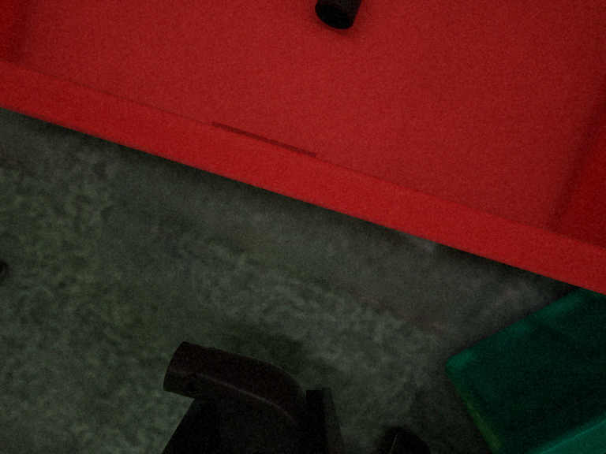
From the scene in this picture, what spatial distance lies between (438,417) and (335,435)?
110 mm

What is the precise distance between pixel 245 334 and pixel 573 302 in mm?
190

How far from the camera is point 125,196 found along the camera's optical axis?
18.3cm

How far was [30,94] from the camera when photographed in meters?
0.095

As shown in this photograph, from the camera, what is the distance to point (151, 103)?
0.172m

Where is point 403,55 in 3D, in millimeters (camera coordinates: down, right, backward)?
(-93, 54, -168)

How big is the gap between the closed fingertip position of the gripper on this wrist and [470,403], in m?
0.104

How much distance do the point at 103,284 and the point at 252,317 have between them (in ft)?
0.304

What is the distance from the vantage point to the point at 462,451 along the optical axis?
198 mm

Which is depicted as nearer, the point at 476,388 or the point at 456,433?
the point at 476,388

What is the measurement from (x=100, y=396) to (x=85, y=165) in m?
0.144

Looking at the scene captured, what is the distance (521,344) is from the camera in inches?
6.62

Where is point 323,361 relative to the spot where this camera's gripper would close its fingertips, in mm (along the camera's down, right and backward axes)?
(-5, 31, -41)

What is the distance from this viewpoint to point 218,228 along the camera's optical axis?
0.184 metres

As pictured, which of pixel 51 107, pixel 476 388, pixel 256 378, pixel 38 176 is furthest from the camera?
pixel 38 176

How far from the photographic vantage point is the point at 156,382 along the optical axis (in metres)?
0.195

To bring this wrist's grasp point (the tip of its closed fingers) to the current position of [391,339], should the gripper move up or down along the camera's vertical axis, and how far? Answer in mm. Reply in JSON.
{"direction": "up", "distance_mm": 19}

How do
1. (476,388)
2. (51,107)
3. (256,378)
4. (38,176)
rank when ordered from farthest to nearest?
(38,176), (476,388), (256,378), (51,107)

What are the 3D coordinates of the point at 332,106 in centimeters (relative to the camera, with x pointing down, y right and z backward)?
(-6.6, 1.6, -17.1)

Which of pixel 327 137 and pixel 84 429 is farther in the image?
pixel 84 429

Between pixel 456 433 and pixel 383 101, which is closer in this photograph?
pixel 383 101

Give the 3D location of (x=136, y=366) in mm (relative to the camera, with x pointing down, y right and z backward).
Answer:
(88, -104, -194)

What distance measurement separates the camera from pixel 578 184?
0.168 m

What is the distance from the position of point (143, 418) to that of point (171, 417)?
0.018m

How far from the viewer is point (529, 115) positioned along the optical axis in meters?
0.171

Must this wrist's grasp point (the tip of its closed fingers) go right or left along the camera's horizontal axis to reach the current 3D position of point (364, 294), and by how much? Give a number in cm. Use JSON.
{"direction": "right", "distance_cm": 5.5}

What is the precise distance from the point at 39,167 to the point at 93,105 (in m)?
0.125
